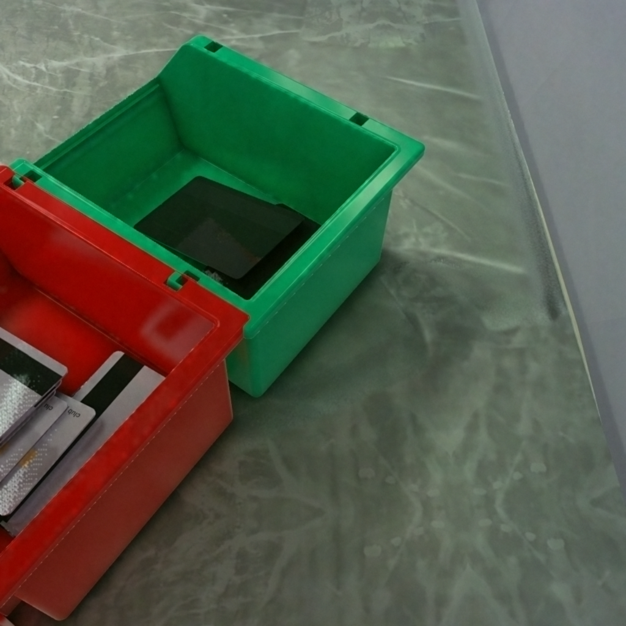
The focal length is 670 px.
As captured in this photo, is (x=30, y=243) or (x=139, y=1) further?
(x=139, y=1)

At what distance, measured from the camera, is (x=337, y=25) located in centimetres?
50.0

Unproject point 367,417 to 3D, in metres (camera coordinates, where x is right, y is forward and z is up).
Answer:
(0.026, 0.320, -0.050)

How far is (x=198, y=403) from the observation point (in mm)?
269

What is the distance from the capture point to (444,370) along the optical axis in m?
0.34

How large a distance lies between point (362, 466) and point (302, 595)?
62 mm

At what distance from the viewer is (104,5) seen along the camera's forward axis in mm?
507

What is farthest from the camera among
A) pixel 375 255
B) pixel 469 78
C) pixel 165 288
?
pixel 469 78

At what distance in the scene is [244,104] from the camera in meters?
0.35

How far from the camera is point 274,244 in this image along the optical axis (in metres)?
0.35

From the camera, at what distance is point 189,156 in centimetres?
41.1

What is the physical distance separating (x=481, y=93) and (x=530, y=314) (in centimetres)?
18.3

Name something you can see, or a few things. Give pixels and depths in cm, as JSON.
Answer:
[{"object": "black card", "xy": [220, 233], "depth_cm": 35.9}, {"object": "green open bin", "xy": [220, 93], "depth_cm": 35.8}]

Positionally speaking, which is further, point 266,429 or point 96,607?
point 266,429

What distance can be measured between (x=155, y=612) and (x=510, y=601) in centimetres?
14.4

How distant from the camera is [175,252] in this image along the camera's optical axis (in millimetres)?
368

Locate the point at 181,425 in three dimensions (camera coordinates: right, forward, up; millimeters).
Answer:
(-52, 266, -44)

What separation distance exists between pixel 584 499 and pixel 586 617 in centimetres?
5.0
